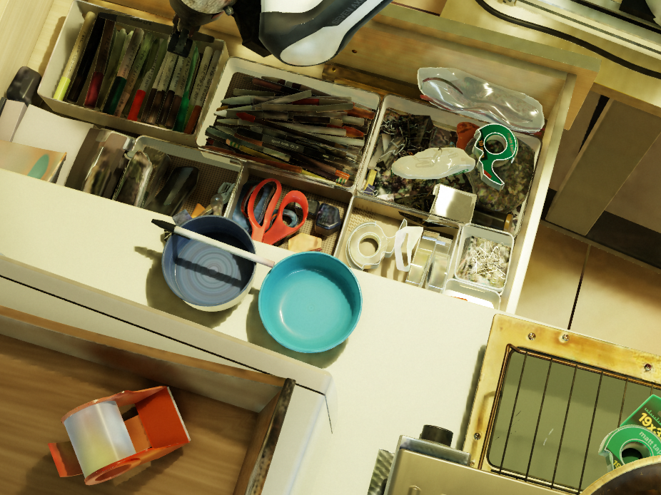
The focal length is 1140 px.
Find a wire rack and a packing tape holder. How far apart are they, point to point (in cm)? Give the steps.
Wire rack: at (614, 375), depth ≈ 117.3 cm
Packing tape holder: at (95, 440), depth ≈ 91.4 cm
Gap in the image plane ≈ 47.6 cm
Depth gap = 117.3 - 91.4 = 25.9 cm
Distance = √(gap in the image plane² + depth gap²) = √(47.6² + 25.9²) = 54.2 cm
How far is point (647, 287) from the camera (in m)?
2.297
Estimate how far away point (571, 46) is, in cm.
160.1
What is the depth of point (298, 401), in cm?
99.3
